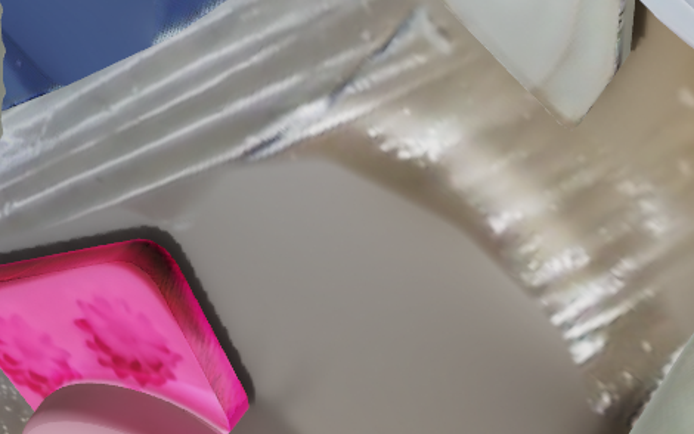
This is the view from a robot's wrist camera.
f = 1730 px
* **viewer distance to the bright pink block at (90,309) (inches):** 17.2
* **pixel (49,262) camera distance (inches):** 17.5
* **measured depth of pixel (179,269) (inches):** 16.6
* **nearest to cam (pixel (535,16)|pixel (59,74)):** pixel (535,16)
